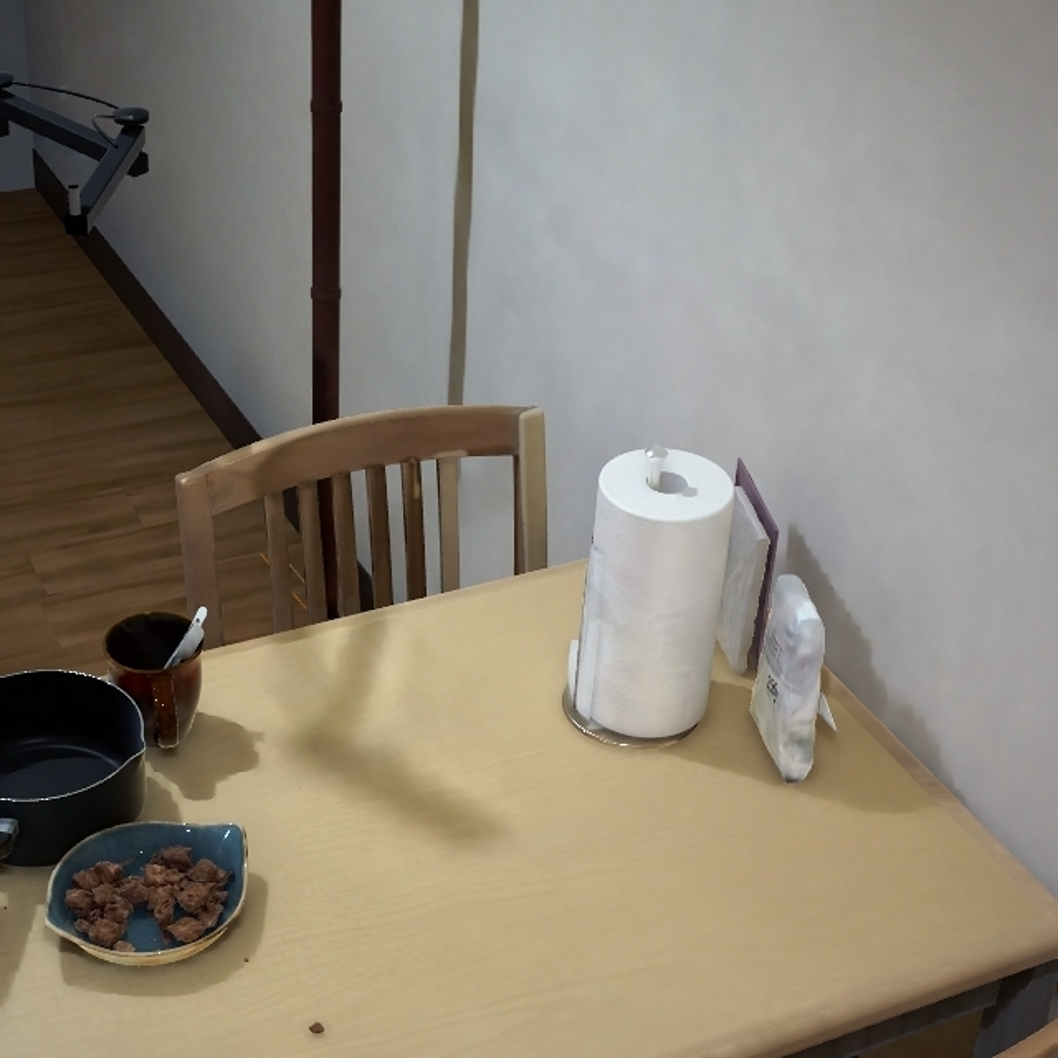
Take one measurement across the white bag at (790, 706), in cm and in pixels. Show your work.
Actual span ≈ 21.1 cm
Opposite edges: (775, 581), (800, 780)
Span in pixels = √((800 − 775)² + (780 − 581)²) = 201 px
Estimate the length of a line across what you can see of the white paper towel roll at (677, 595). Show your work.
Actual span ≈ 12.4 cm
Opposite edges: (603, 587), (720, 600)
Span in pixels = √((720 − 603)² + (600 − 587)²) = 118 px
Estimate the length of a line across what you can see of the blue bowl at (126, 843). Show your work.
Actual span ≈ 18.5 cm
Opposite edges: (46, 893), (246, 893)
Span in pixels = 246 − 46 = 200 px
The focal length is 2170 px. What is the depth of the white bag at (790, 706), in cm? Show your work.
Depth = focal length × actual span / span in pixels = 2170 × 21.1 / 201 = 227.8 cm
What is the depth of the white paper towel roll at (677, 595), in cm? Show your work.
Depth = focal length × actual span / span in pixels = 2170 × 12.4 / 118 = 228.0 cm
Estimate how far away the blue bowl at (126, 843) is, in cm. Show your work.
Depth = focal length × actual span / span in pixels = 2170 × 18.5 / 200 = 200.7 cm
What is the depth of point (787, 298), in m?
2.359
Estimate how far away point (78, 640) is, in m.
3.681
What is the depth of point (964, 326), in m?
2.091
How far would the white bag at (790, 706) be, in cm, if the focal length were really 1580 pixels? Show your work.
Depth = focal length × actual span / span in pixels = 1580 × 21.1 / 201 = 165.9 cm
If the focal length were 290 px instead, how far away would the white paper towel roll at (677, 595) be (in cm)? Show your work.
Depth = focal length × actual span / span in pixels = 290 × 12.4 / 118 = 30.5 cm
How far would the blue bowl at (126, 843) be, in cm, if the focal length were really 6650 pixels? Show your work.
Depth = focal length × actual span / span in pixels = 6650 × 18.5 / 200 = 615.1 cm
